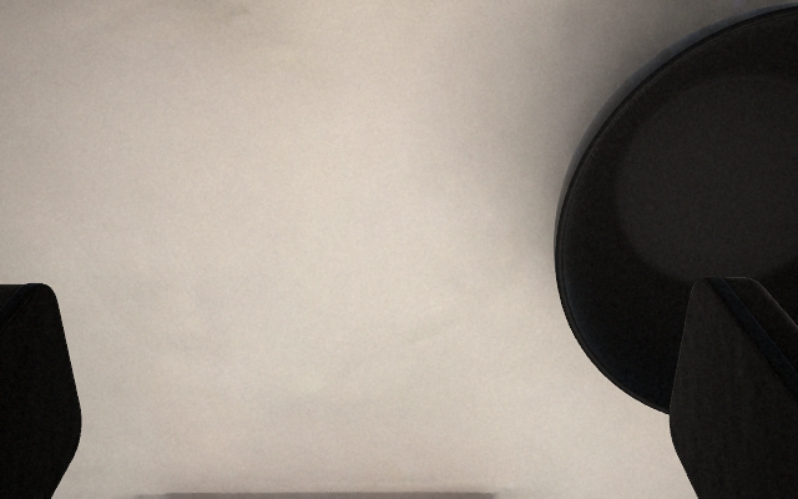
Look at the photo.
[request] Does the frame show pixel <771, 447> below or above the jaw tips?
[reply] below
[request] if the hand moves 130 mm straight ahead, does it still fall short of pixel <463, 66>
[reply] yes
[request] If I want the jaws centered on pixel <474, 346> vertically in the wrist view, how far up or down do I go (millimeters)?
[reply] down by 163 mm
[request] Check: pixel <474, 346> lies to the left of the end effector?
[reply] no
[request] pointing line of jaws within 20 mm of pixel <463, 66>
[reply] no
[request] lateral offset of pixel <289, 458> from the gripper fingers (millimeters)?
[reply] left by 55 mm
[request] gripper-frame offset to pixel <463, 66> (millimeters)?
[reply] right by 30 mm, then down by 27 mm, then forward by 253 mm
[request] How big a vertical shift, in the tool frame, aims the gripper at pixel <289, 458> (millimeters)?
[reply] down by 235 mm
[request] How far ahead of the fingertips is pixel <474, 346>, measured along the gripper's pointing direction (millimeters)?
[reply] about 248 mm
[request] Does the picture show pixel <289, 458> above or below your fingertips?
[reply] below
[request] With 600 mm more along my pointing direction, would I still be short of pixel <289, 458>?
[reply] no
